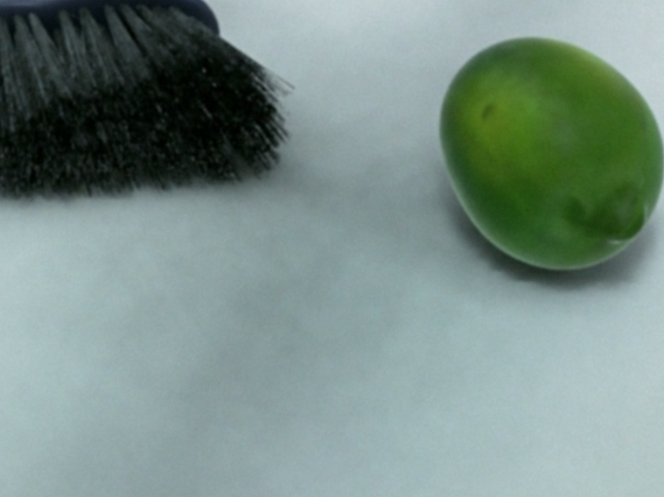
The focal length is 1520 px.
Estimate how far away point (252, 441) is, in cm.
42.5
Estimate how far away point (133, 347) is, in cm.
45.7
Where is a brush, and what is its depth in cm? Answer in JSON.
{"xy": [15, 47], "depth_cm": 53.2}
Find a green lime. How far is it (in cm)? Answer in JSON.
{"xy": [590, 179], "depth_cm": 43.3}
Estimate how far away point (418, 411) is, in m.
0.431
